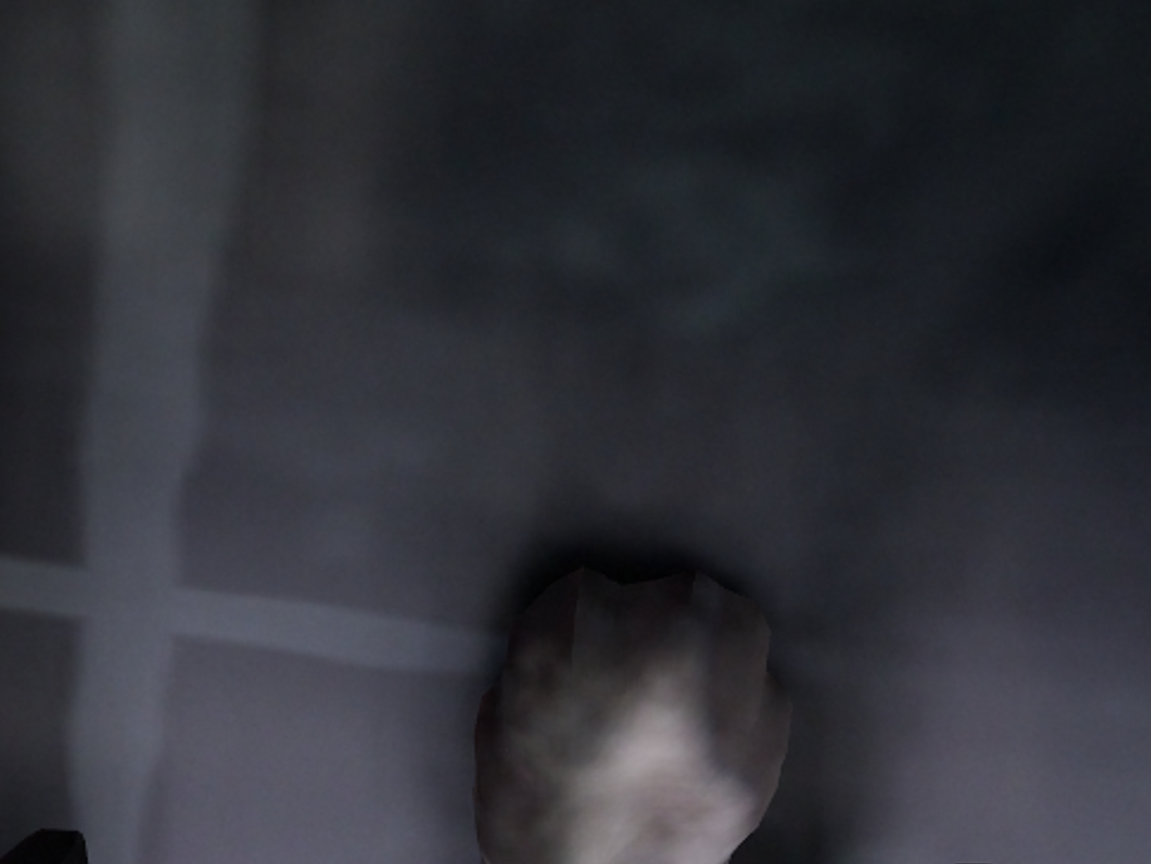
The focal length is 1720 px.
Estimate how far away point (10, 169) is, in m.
0.10
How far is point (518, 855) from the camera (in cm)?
14.9
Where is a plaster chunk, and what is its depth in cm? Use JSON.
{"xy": [599, 684], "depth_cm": 13.2}
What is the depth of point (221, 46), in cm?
9.6
